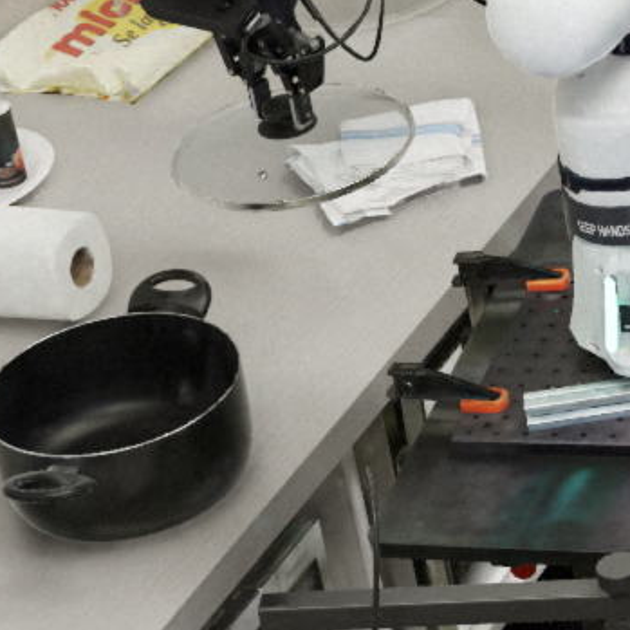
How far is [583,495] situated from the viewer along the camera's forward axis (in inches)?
106.82

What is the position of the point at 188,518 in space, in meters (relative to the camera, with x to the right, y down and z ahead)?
(-0.113, 0.183, 2.967)

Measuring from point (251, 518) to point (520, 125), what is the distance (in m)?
0.736

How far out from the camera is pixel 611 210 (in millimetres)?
2728

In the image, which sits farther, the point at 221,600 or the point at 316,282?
the point at 316,282

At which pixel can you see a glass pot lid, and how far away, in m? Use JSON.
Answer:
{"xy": [280, 156], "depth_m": 3.203}

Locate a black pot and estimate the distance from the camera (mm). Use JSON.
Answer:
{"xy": [165, 450], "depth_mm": 2915}

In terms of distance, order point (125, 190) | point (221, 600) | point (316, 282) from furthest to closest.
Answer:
point (125, 190), point (316, 282), point (221, 600)

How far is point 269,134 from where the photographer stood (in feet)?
10.603

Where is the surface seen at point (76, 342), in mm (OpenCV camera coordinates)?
(-225, 26, 3116)

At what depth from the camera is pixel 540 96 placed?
3574mm

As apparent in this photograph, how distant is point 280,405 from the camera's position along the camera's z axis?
3.121m

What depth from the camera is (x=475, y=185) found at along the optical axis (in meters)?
3.428

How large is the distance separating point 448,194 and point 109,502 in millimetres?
656

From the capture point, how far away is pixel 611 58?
271.7 centimetres

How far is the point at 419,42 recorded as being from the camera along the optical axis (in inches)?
147.56

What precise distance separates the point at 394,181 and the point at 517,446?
2.327 ft

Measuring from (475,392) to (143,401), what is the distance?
0.436m
